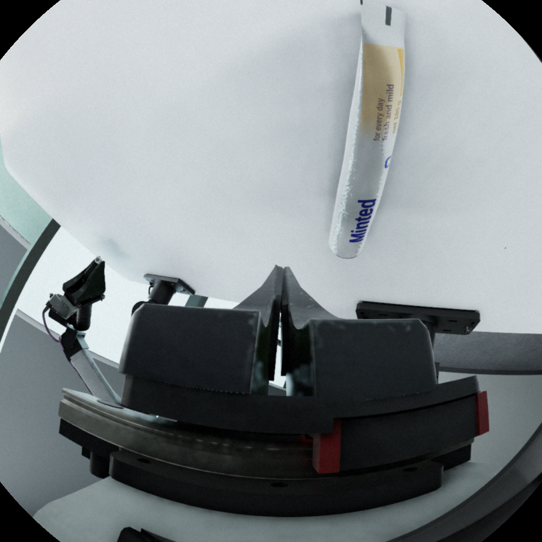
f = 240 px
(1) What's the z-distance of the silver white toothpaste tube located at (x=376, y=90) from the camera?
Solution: 8.1 cm
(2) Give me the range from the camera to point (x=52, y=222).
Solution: 88.2 cm
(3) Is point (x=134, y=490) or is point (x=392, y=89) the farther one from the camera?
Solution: point (x=392, y=89)
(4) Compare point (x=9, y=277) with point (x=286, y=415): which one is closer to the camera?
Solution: point (x=286, y=415)
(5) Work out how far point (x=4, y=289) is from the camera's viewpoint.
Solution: 64.9 cm
